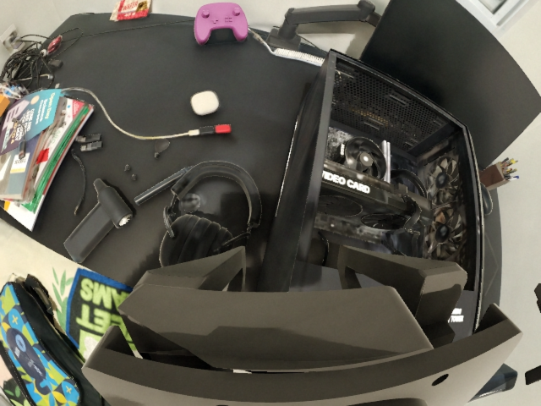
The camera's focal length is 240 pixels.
Do we move right or left to line up with the black headphones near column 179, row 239? left
how far is the hand from the black pc case near column 297, row 253 at the finger tips
Measure in centimeters. Number only. 10.1
Relative to my gripper, is the spot at column 270, row 233 on the left or the right? left
The spot at column 244, row 220 is on the left or the right of the end effector? left
